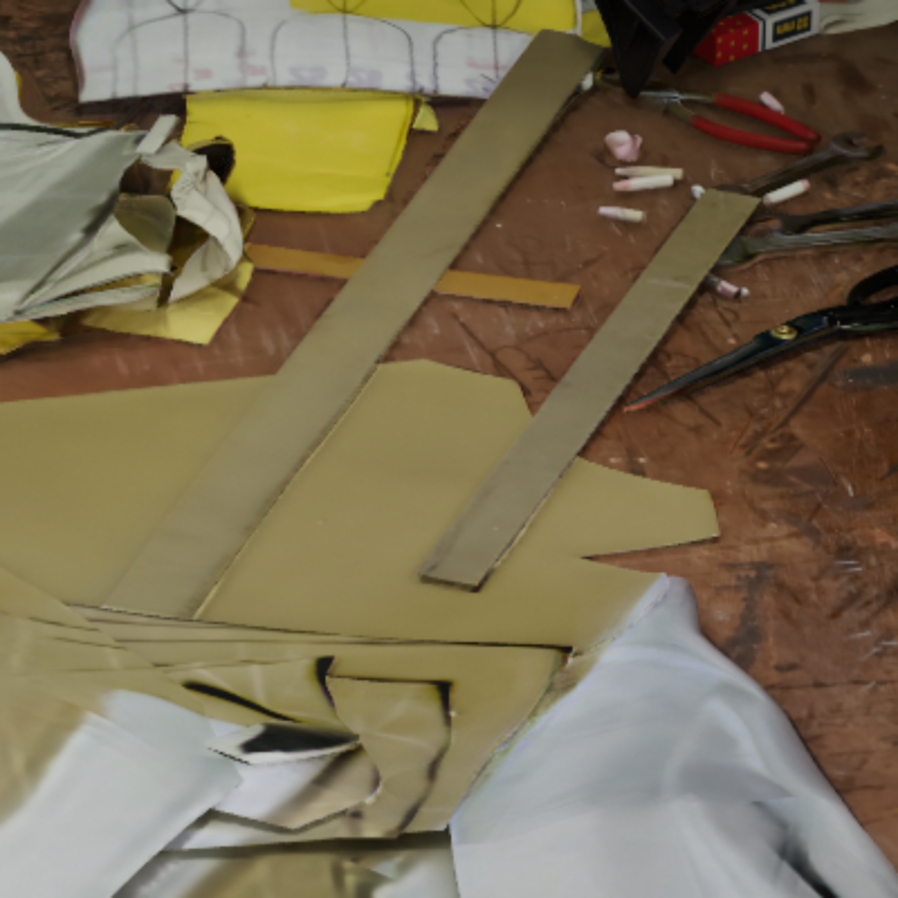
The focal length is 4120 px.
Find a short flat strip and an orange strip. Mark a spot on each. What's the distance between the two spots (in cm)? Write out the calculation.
Short flat strip: pixel (620, 346), depth: about 252.5 cm
Orange strip: pixel (497, 283), depth: about 260.5 cm
Offset across the image: about 8.1 cm
Depth offset = 260.5 - 252.5 = 8.0 cm
Total distance = sqrt(offset across the image^2 + depth offset^2) = sqrt(8.1^2 + 8.0^2) = 11.4 cm
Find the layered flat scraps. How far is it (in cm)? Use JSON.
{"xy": [306, 753], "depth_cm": 216.7}
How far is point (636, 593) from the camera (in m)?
2.27
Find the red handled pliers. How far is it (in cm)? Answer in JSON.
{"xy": [670, 97], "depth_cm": 279.7}
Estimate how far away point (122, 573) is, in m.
2.35
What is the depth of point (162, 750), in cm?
216.7
